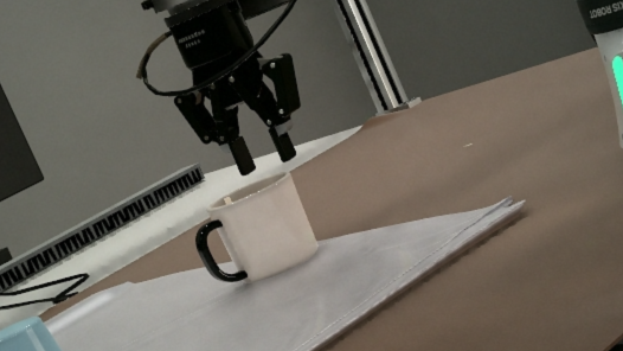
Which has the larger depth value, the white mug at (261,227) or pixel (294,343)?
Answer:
The white mug at (261,227)
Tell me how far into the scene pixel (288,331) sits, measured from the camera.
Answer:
Around 1.26 m
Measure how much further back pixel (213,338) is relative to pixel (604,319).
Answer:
Around 0.45 m
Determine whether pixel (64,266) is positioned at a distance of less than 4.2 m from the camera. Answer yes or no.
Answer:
Yes
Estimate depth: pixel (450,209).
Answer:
Around 1.49 m
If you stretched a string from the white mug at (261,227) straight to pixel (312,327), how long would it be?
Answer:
Around 0.29 m
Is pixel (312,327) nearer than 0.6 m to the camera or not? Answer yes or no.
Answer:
No
